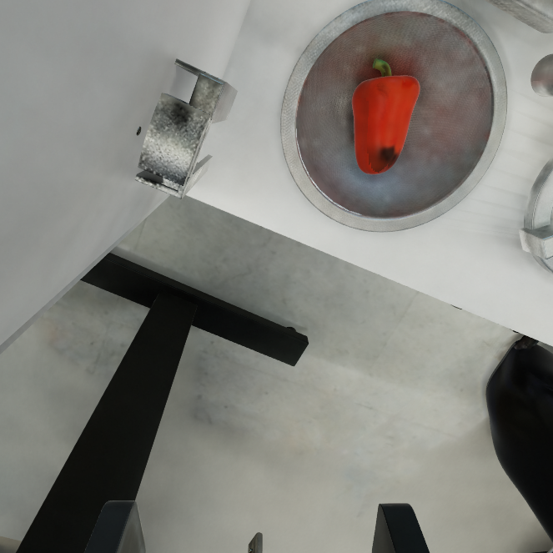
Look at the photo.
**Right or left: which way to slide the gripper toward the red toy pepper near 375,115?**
Right.

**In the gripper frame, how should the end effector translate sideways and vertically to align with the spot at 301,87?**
Right by 2.3 centimetres and up by 10.8 centimetres.

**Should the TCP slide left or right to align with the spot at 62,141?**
Left.

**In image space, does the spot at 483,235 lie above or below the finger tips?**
Above.

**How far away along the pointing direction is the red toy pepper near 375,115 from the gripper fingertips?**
23.1 centimetres.

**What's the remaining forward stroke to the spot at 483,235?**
21.2 centimetres.

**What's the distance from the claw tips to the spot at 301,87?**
23.4 centimetres.

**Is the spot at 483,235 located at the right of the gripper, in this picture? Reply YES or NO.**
YES.

